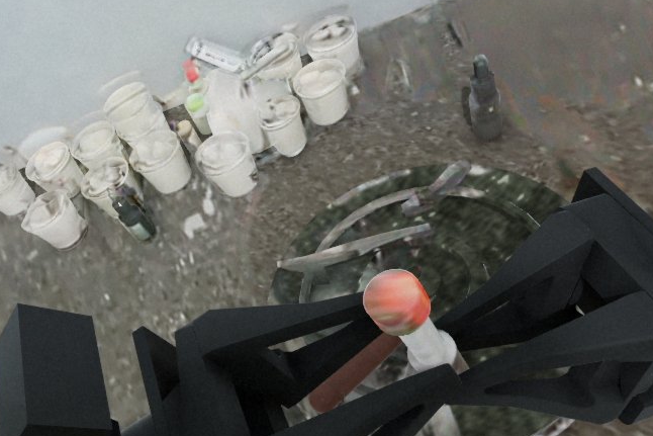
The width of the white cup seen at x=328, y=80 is 2 inches.
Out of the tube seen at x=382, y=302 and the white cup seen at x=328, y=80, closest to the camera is the tube.
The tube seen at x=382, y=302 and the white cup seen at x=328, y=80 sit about 19 inches from each other.
